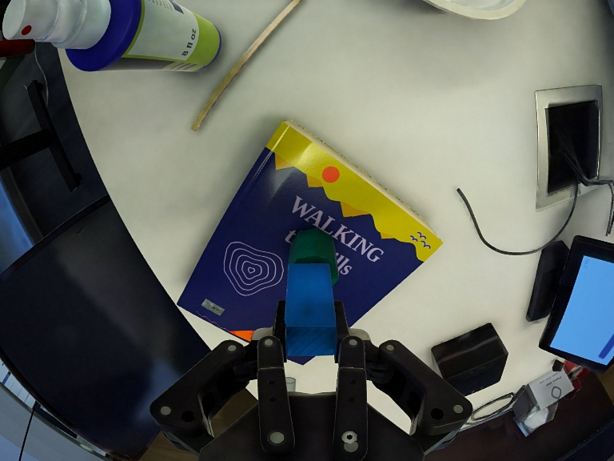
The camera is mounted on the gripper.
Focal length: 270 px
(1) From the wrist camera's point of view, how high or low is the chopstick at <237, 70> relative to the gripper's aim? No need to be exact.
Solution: Nudge it 17 centimetres up.
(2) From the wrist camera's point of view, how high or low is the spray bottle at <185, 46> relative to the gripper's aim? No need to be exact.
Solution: Nudge it 17 centimetres up.
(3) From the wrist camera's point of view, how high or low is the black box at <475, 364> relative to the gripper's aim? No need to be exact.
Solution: Nudge it 20 centimetres down.
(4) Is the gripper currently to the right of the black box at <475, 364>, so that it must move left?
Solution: No.
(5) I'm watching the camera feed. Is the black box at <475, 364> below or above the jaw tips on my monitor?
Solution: The black box at <475, 364> appears below the jaw tips in the photo.
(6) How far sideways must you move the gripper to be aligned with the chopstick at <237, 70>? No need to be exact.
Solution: 6 centimetres to the left, more or less.
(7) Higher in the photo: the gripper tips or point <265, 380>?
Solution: The gripper tips are higher in the photo.
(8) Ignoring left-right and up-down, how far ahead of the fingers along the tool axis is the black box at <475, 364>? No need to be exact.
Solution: Something like 9 centimetres.
